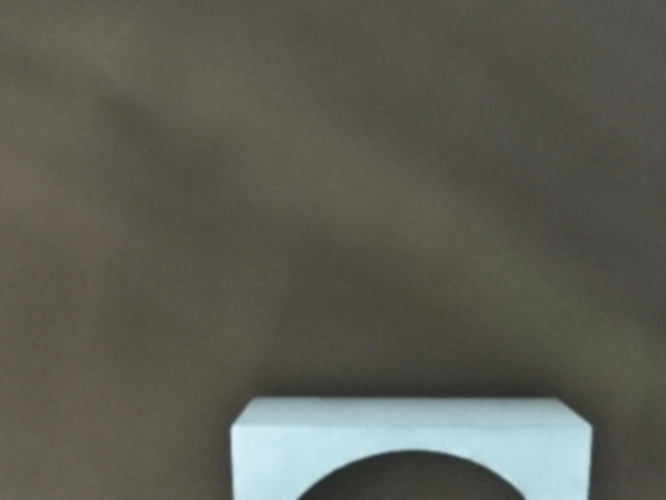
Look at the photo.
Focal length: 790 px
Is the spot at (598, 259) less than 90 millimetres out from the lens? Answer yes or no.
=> No.
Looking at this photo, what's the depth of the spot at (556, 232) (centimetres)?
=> 11.7 centimetres.
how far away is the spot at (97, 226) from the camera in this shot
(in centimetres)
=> 12.0 centimetres.
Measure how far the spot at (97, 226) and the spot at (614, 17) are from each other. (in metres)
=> 0.087 metres.
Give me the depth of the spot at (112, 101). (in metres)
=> 0.120 metres.
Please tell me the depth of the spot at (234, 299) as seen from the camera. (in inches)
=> 4.7 inches.
